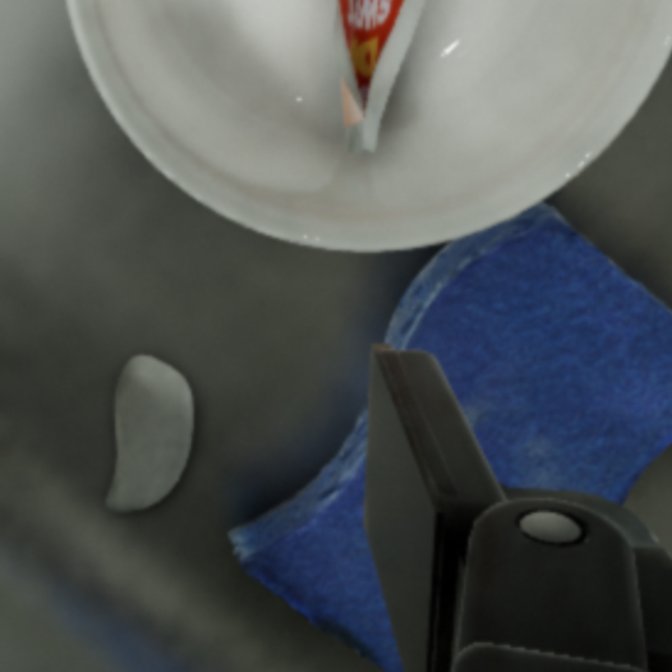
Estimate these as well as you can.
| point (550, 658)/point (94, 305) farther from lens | point (94, 305) |
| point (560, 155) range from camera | 258 millimetres |
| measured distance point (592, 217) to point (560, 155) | 61 millimetres |
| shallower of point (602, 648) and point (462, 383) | point (602, 648) |
